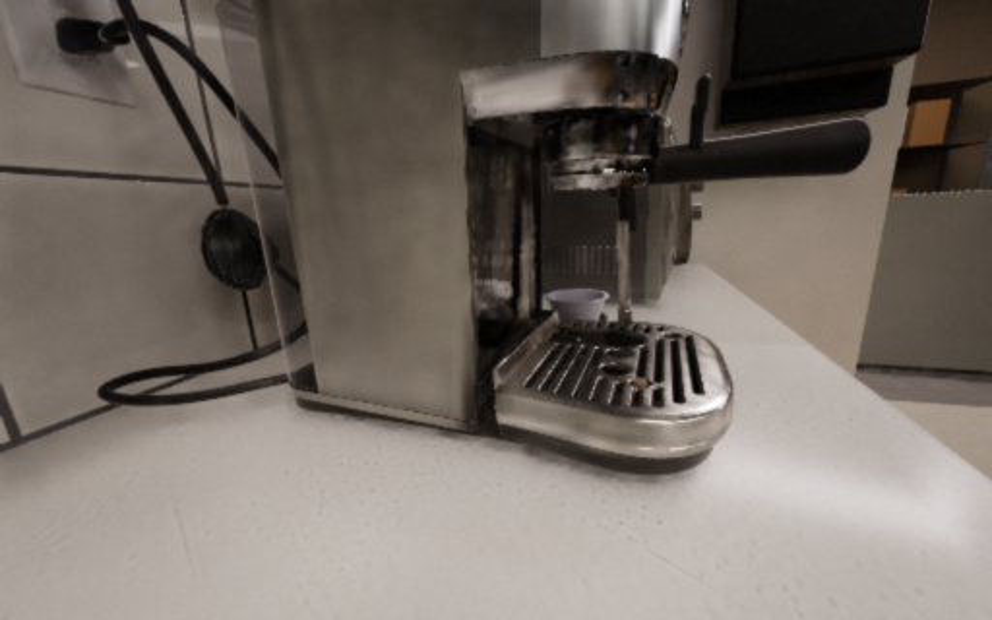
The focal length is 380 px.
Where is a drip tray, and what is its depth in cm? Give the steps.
Location: (651, 417)
Edge pixels: (494, 380), (732, 409)
Apparent span = √((732 - 494)² + (409 - 380)²) = 240 px
Actual span ≈ 13.7 cm
Depth = focal length × actual span / apparent span = 380 × 13.7 / 240 = 21.7 cm
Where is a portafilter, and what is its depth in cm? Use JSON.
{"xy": [843, 148], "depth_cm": 21.1}
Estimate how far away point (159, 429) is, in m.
0.303
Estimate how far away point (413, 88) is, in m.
0.205
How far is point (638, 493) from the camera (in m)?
0.207
